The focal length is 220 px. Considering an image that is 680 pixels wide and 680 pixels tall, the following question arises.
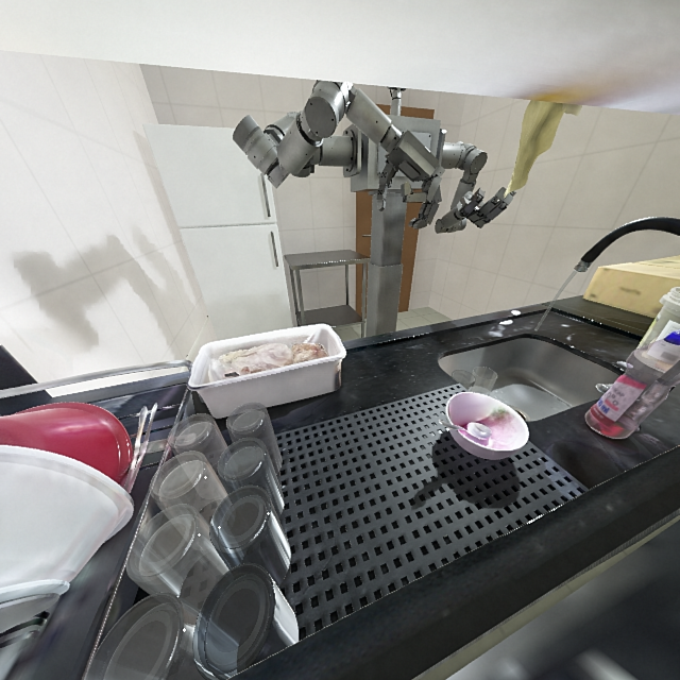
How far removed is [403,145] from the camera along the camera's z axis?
490 mm

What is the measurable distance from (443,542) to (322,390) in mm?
335

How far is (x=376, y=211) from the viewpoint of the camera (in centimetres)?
104.4

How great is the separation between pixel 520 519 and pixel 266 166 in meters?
0.907

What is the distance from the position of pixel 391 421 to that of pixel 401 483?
12.5 cm

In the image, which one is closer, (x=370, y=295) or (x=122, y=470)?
(x=122, y=470)

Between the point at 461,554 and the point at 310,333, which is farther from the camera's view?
the point at 310,333

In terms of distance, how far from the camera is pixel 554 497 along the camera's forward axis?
33.9 cm

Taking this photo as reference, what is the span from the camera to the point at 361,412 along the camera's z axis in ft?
1.619

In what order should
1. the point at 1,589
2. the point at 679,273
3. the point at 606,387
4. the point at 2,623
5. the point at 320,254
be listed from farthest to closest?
the point at 320,254 → the point at 679,273 → the point at 606,387 → the point at 2,623 → the point at 1,589

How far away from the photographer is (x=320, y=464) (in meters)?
0.395

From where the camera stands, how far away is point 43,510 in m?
0.217

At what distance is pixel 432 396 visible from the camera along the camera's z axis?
52.7cm

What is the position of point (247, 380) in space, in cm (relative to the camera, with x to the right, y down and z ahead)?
(-19.0, 8.4, 46.0)

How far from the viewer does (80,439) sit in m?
0.308

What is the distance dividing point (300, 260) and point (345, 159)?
1250 millimetres

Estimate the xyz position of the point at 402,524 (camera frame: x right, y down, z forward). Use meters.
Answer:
(0.088, 0.261, 0.318)
